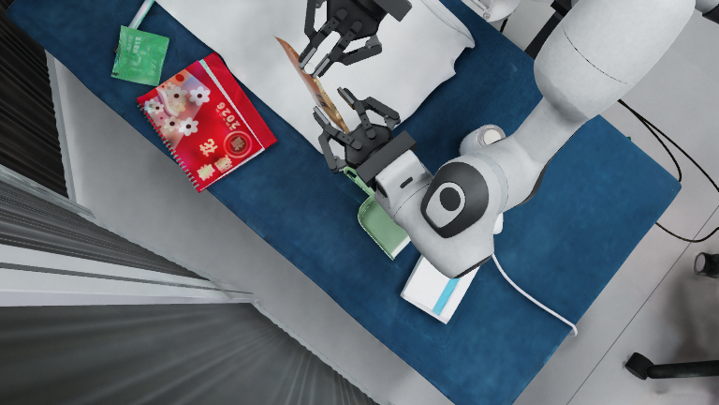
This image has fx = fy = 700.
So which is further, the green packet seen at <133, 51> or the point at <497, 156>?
The green packet seen at <133, 51>
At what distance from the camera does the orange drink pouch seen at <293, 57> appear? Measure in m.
Approximately 1.05 m
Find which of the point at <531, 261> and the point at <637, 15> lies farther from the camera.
The point at <531, 261>
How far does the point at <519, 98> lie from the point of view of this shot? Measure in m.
Approximately 1.35 m
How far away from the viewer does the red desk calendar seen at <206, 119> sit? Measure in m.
Approximately 1.29 m
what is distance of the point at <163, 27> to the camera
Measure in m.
Approximately 1.33 m
